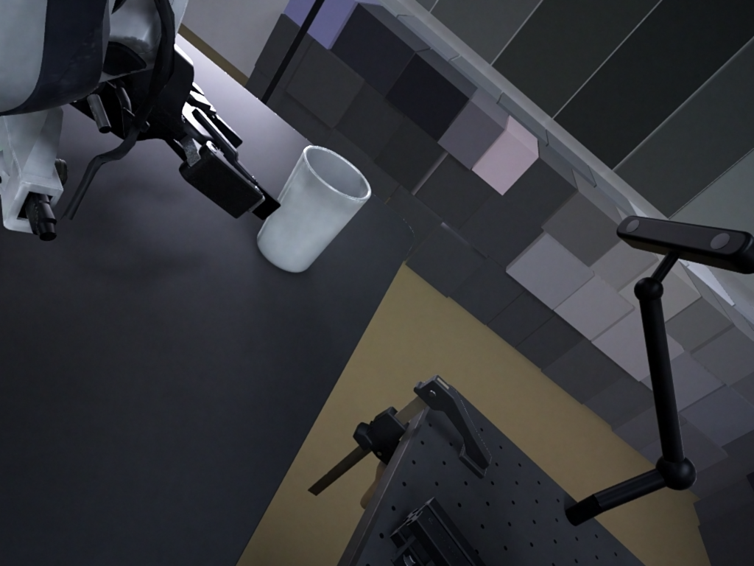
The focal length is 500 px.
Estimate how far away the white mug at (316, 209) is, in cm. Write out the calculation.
Real span ≈ 14.4 cm
Edges: (284, 270), (344, 159)
Span in pixels = sqrt((344 - 284)^2 + (270 - 159)^2) = 126 px
Depth = focal length * real span / span in pixels = 500 * 14.4 / 126 = 57.1 cm
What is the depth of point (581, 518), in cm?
57.5
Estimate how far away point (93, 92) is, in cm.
30.3
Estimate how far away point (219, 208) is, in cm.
58.2
